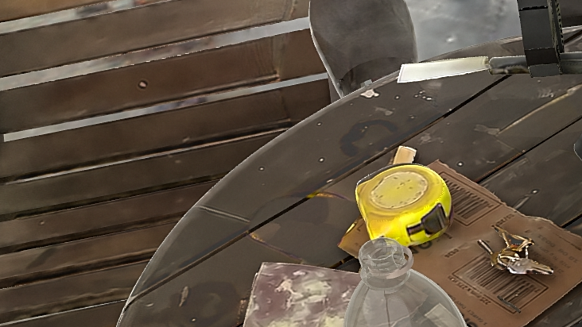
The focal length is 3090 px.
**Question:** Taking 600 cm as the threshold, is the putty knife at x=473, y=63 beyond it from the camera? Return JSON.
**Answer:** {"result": false}

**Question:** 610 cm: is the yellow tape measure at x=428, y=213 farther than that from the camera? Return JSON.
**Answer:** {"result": false}

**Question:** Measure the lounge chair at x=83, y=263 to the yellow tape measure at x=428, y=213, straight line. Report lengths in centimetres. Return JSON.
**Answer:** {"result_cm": 69}

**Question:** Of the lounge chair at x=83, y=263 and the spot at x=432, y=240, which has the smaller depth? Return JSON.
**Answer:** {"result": "spot at x=432, y=240"}

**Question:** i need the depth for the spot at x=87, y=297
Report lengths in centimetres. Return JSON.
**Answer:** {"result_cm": 311}

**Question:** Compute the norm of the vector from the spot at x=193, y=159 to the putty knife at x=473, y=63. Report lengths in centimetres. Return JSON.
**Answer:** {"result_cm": 73}

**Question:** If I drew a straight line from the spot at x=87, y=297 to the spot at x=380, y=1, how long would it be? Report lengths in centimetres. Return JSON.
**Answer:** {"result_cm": 42}

